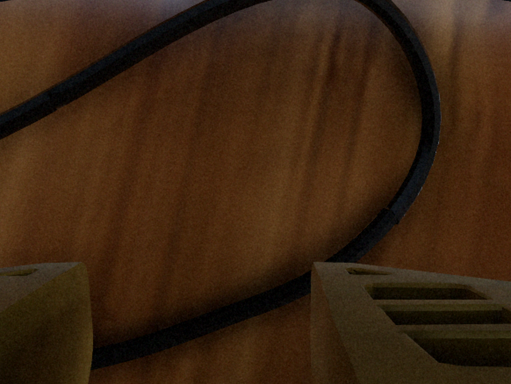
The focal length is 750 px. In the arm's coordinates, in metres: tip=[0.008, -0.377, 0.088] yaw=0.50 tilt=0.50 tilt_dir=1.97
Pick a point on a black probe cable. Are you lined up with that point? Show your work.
Black probe cable: pixel (198, 11)
Where the gripper would land: (203, 284)
Offset right in the picture ~ -0.001 m
Offset up in the picture ~ 0.042 m
Picture right, in the arm's axes = (cos(yaw), sin(yaw)) = (cos(0.50), sin(0.50)) = (0.878, 0.479)
Picture up, in the arm's axes = (-sin(yaw), cos(yaw)) = (-0.479, 0.878)
Move = offset right * picture right + offset up * picture up = -0.001 * (0.878, 0.479) + 0.042 * (-0.479, 0.878) = (-0.021, 0.036) m
Goal = tip + move = (0.008, -0.377) + (-0.021, 0.036) = (-0.013, -0.341) m
Distance to move = sqrt((-0.021)**2 + 0.036**2) = 0.042 m
Lined up (within 0.02 m)? 0.042 >= 0.02, so no
